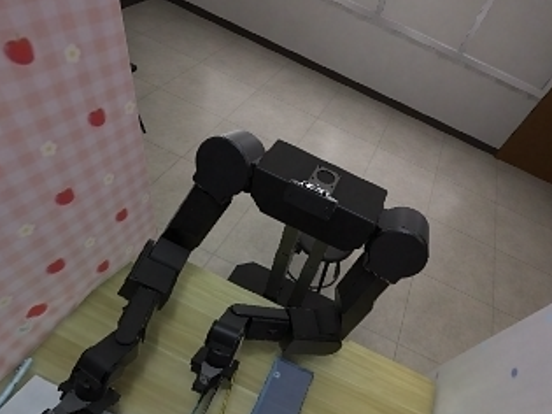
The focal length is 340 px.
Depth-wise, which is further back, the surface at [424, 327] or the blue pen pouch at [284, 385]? the surface at [424, 327]
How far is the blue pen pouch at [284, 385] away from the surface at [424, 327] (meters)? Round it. 1.39 m
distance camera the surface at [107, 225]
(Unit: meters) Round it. 0.89 m
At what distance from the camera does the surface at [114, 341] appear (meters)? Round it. 0.69 m
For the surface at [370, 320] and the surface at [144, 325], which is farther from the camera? the surface at [370, 320]
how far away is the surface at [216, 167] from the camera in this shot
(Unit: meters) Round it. 0.72 m
